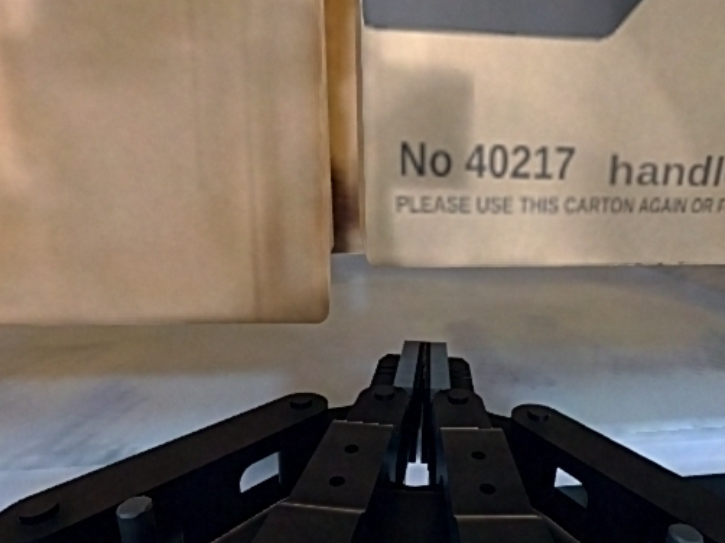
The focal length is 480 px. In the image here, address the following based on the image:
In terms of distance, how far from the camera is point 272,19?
11.4 cm

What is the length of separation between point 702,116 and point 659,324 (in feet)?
0.477

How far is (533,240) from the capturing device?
12.4 cm

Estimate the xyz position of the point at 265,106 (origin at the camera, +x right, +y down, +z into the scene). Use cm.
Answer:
(-1.9, -3.5, 11.7)

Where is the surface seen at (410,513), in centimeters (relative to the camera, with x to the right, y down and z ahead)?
(0.9, 4.0, 7.4)

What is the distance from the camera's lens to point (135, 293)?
0.122m

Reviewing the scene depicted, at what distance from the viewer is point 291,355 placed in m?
0.210

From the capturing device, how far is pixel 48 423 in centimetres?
16.6

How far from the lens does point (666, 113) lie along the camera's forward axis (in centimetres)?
12.0

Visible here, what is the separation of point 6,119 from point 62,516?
8.3 cm

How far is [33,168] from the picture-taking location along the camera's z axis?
0.118 metres

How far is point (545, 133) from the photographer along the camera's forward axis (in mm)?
121

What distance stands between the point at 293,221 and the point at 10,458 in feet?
0.355

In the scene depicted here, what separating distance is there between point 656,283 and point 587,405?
7.91 inches

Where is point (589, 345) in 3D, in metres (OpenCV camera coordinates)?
(0.108, 0.036, 0.207)

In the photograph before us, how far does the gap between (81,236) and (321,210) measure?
53 millimetres

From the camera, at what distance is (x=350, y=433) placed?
0.286ft
